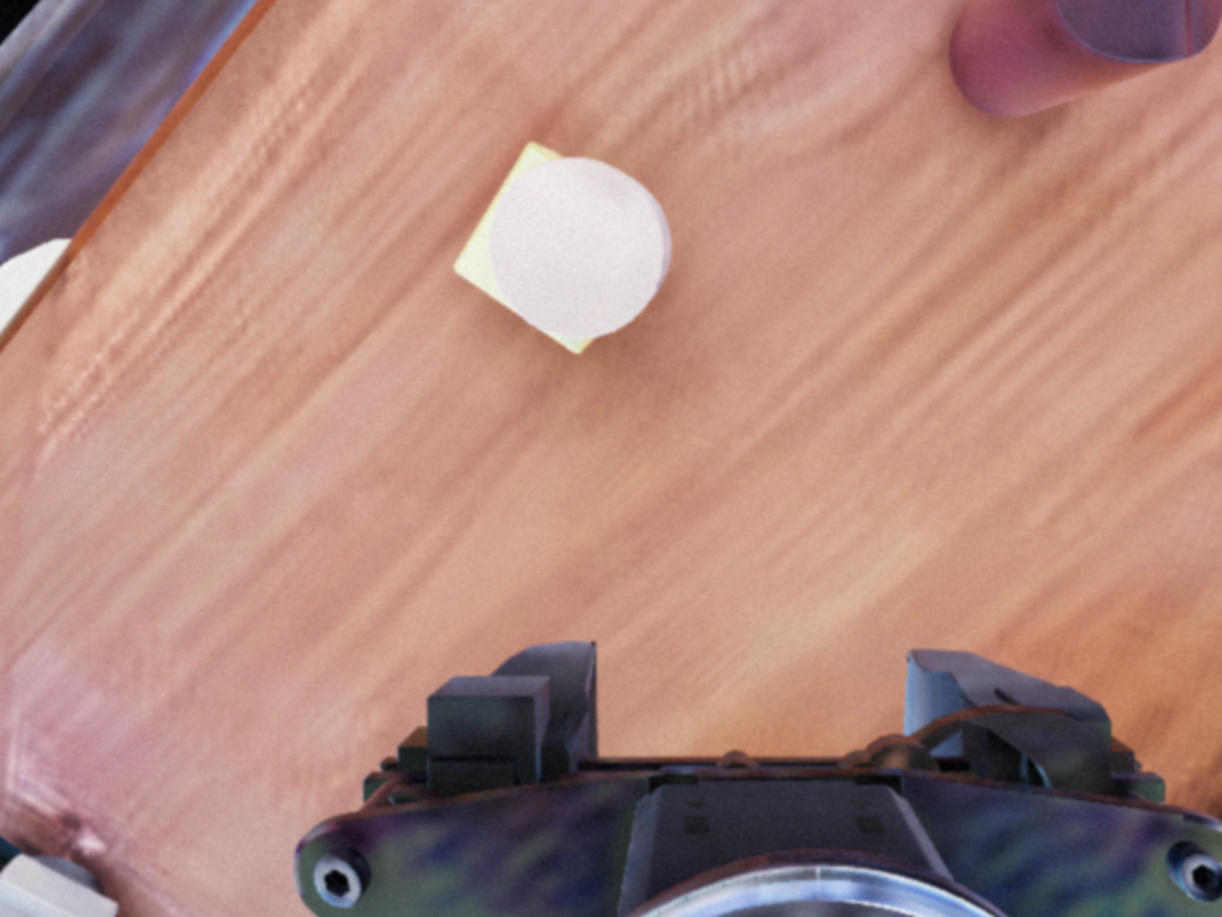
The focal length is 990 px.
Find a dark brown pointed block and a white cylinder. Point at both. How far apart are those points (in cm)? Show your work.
Dark brown pointed block: at (1081, 6), depth ≈ 14.4 cm
White cylinder: at (544, 261), depth ≈ 16.3 cm
Offset in the image plane ≈ 8.7 cm
Depth offset = 16.3 - 14.4 = 1.9 cm
Distance = √(offset in the image plane² + depth offset²) = √(8.7² + 1.9²) = 8.9 cm
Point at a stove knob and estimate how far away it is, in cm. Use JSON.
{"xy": [20, 912], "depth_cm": 24.2}
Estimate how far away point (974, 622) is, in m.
0.245
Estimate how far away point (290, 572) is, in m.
0.243
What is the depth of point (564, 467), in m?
0.235
